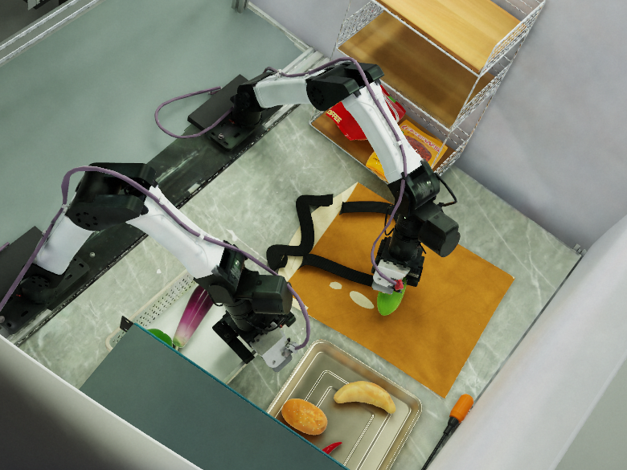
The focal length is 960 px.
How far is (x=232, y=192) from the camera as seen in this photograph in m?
2.03

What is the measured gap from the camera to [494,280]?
2037 millimetres

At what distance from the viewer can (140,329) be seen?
1.45 meters

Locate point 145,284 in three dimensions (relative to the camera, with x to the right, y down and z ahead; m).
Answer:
(-0.328, 0.098, 1.868)

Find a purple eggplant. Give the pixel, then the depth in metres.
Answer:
(196, 313), 1.816 metres

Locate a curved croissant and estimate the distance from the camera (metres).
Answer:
(372,397), 1.801 metres

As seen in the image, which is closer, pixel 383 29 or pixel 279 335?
pixel 279 335

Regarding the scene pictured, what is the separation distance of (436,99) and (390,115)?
0.22m

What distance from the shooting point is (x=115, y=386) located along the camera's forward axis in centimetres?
139.7

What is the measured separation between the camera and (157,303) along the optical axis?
178.4 centimetres

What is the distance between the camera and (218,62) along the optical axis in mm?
2220

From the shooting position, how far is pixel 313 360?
6.076 feet

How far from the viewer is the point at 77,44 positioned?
2.17 m

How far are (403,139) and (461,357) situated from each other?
46.8cm

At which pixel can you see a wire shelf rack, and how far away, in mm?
[423,24], 1815 mm

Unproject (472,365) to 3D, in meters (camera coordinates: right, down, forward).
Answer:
(0.316, 0.261, 1.920)

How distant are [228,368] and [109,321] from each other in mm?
243

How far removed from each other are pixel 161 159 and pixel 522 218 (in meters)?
0.81

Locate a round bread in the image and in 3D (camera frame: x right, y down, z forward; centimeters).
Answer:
[294,414], at (-3.5, 32.7, 174.6)

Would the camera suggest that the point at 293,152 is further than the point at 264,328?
Yes

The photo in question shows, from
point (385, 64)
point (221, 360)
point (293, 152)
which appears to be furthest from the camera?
point (293, 152)
